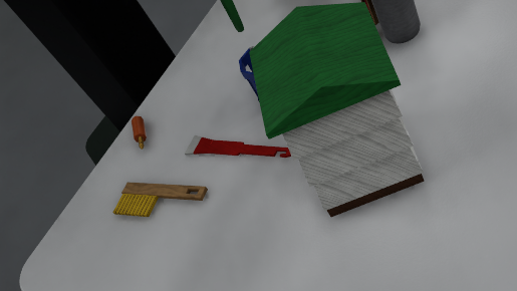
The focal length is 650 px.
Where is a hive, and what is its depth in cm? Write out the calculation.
Location: (353, 140)
Edges: (294, 8), (369, 202)
Size in pixels = sqrt((369 - 294)^2 + (202 - 8)^2) = 208 px
Physical size: about 19.2 cm
Distance = focal length * physical size / size in pixels = 650 * 19.2 / 208 = 60.0 cm
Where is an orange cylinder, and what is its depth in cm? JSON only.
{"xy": [136, 125], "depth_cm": 79.5}
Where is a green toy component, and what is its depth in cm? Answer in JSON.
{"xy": [238, 24], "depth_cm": 71.3}
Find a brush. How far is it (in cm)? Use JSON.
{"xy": [138, 196], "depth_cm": 73.1}
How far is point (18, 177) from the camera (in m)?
2.174
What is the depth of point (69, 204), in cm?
77.2
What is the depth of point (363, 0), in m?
0.749
